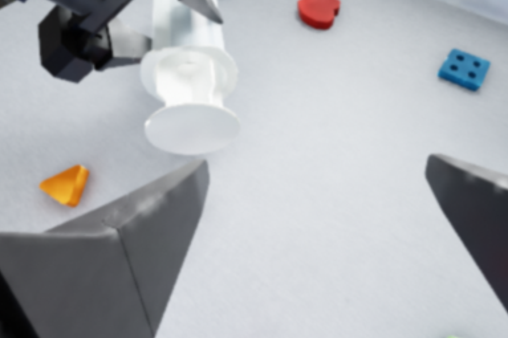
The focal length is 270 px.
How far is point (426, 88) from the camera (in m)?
0.33
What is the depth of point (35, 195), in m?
0.28
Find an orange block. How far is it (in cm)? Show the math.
Position in the image: (70, 195)
Edges: (56, 199), (72, 167)
Apparent size = sqrt((72 - 56)**2 + (199 - 167)**2) = 36 px
Real size ~ 3.3 cm
Distance = focal length * real size / apparent size = 270 * 3.3 / 36 = 24.8 cm
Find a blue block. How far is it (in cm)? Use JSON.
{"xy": [460, 68], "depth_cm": 32.6}
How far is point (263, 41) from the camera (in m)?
0.38
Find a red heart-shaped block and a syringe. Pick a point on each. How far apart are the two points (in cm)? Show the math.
Red heart-shaped block: at (315, 17), depth ~ 37.6 cm
Syringe: at (189, 127), depth ~ 21.4 cm
Difference in the image plane ~ 19.6 cm
Depth difference = 37.6 - 21.4 = 16.2 cm
Total distance = sqrt(difference in the image plane**2 + depth difference**2) = sqrt(19.6**2 + 16.2**2) = 25.4 cm
